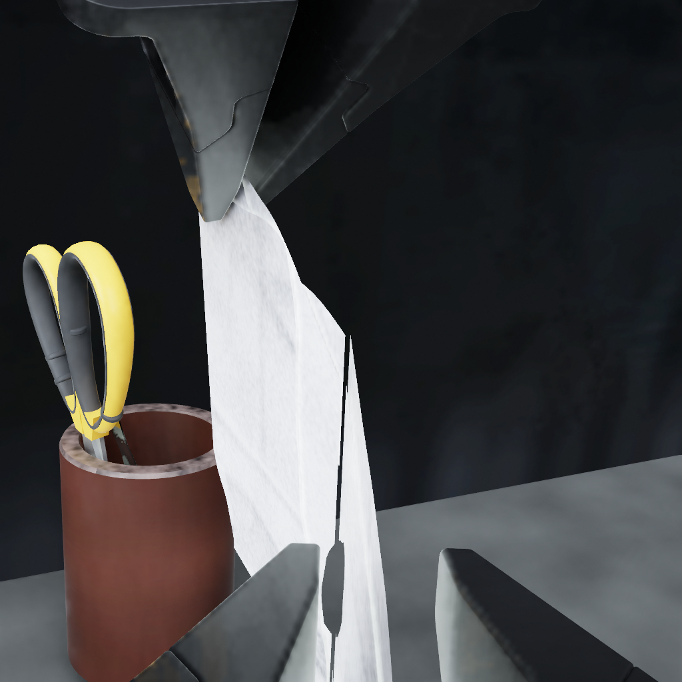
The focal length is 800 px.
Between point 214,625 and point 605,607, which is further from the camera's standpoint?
point 605,607

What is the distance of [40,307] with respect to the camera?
35.6 centimetres

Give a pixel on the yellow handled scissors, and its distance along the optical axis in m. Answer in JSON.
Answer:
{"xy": [77, 385], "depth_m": 0.339}

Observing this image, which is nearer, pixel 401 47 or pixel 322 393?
pixel 401 47

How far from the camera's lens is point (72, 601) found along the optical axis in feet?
1.199

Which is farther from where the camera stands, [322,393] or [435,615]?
[322,393]

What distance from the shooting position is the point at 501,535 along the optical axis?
52.9cm

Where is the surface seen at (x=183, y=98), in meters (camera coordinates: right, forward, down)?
(-0.023, 0.117, -0.036)

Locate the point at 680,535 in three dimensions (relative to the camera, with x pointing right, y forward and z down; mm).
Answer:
(232, 545, 133)

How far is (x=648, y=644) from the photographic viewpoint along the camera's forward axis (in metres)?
0.429

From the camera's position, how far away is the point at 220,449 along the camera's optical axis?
21.9 cm

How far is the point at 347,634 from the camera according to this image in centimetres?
14.9

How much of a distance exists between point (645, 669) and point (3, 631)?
32.9 cm

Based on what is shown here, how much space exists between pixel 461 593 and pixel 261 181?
97mm

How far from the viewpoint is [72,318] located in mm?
326

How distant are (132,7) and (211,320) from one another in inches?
4.32

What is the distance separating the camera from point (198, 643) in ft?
0.237

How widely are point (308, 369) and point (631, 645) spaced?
355 mm
